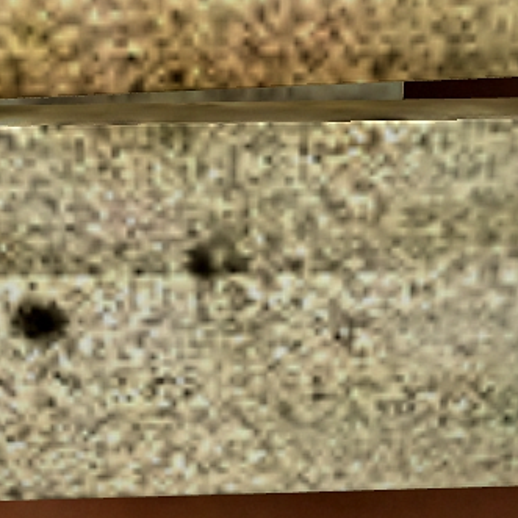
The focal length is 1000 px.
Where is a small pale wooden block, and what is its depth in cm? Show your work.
Pixel: (338, 221)
Edges: (189, 103), (196, 494)
Size in the image = sqrt((196 - 189)**2 + (494 - 103)**2) = 391 px
True size ~ 3.4 cm
Depth = focal length * true size / size in the image = 1000 * 3.4 / 391 = 8.7 cm
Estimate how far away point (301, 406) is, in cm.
8.6
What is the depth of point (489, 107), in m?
0.083
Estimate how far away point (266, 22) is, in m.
0.076
